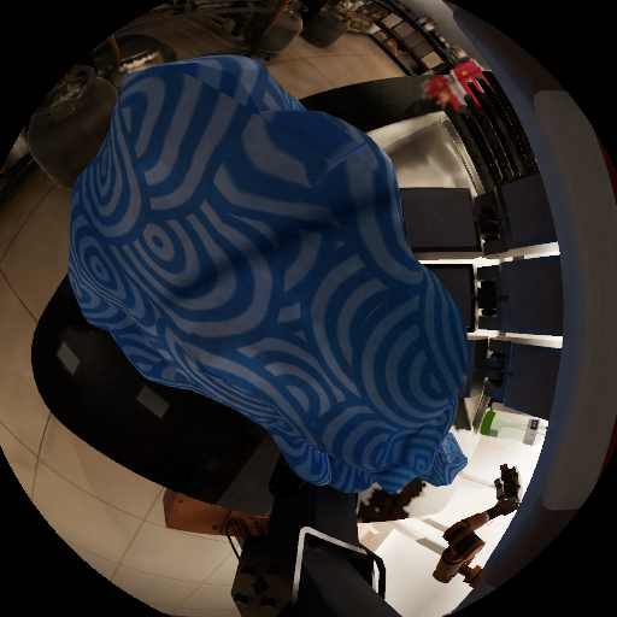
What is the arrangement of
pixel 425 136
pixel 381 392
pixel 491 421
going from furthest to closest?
1. pixel 491 421
2. pixel 425 136
3. pixel 381 392

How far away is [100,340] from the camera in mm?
103

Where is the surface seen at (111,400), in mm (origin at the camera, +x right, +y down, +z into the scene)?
(-127, 60, 104)

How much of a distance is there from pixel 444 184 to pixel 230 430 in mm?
500

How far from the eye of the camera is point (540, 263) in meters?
0.057

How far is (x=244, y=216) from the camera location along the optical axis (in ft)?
0.089

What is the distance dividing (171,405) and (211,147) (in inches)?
6.11

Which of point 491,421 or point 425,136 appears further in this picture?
point 491,421

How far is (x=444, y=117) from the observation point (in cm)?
40.3

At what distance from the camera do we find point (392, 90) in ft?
0.964

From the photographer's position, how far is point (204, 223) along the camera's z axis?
0.098ft

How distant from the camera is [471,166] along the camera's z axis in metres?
0.463

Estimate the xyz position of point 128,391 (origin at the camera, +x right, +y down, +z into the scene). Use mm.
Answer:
(-115, 53, 111)

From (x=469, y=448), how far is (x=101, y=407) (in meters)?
0.809

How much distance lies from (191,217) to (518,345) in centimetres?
12.4

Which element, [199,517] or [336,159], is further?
[199,517]

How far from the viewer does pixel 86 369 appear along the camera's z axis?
0.095m
